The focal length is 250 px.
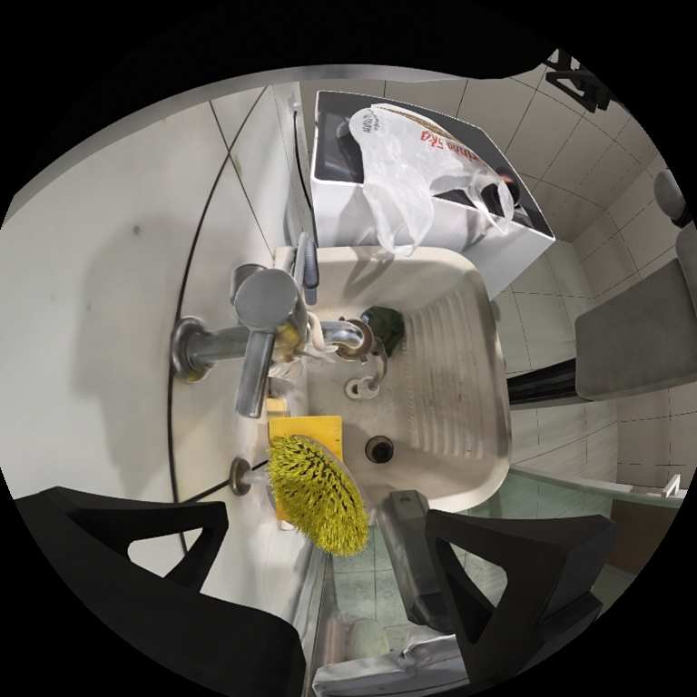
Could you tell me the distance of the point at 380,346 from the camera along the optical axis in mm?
201

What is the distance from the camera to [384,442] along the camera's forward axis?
1.739ft

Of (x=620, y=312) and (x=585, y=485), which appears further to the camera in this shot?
(x=585, y=485)

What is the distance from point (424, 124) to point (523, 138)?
1.094 m

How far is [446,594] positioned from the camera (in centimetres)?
5.5

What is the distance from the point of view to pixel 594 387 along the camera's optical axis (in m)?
0.285

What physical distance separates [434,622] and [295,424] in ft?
0.809

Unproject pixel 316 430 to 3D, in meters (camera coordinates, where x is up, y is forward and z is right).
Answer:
(-0.080, 0.238, -0.032)

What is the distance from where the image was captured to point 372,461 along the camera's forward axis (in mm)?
570

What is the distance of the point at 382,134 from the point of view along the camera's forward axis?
31.5cm

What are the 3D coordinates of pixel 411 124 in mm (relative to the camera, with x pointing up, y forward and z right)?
(367, 292, 103)

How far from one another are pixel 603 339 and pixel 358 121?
23.17 inches

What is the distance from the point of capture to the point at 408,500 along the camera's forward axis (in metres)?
0.331

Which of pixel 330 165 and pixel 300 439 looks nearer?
pixel 300 439

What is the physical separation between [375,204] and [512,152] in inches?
51.48

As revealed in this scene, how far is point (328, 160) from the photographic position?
0.374 metres

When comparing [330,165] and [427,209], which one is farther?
[330,165]
